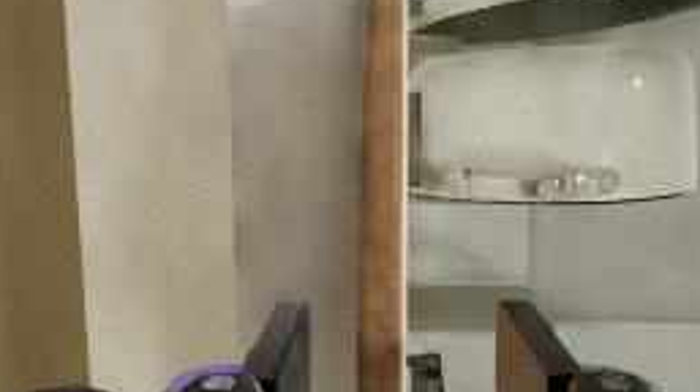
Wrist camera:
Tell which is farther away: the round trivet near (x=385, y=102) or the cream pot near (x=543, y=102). The cream pot
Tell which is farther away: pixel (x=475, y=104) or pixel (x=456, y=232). Pixel (x=456, y=232)
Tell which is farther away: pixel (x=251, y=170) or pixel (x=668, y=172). Pixel (x=668, y=172)
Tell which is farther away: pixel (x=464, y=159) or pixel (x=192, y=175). Pixel (x=464, y=159)
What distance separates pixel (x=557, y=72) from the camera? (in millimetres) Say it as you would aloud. Five hundred seventeen millimetres
